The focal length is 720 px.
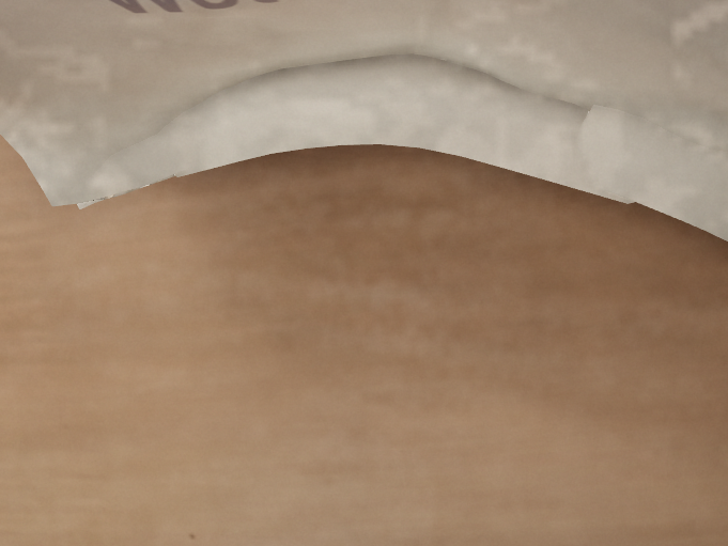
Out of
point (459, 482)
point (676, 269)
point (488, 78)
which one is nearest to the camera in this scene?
point (488, 78)

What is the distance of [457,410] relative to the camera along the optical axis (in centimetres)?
12.8

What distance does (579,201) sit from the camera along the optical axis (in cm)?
11.1

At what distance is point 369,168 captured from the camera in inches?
4.56

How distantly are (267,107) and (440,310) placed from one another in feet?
0.169

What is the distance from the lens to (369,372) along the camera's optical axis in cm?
12.9

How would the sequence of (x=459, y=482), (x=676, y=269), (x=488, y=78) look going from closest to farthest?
(x=488, y=78) < (x=676, y=269) < (x=459, y=482)

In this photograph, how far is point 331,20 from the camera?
6.8cm

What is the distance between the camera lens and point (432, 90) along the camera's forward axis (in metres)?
0.079

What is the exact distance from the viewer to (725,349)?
114 millimetres

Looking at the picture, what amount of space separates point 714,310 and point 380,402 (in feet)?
0.190

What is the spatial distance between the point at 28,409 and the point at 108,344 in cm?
2.7

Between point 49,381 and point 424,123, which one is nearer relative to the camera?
point 424,123

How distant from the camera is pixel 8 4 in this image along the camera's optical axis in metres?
0.063

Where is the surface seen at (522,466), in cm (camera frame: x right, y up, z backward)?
(2.8, -3.5, -12.9)

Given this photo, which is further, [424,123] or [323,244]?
[323,244]

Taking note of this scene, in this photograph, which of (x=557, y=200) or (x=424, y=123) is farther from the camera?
(x=557, y=200)

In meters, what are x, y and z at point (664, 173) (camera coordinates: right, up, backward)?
(0.031, 0.010, -0.075)

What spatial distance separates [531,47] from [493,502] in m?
0.092

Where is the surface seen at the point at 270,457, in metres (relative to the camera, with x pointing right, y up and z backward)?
(-0.018, -0.036, -0.141)

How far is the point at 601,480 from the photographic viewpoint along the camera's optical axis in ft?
0.417

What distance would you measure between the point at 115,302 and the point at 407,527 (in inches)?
2.79

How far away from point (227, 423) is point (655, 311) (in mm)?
81
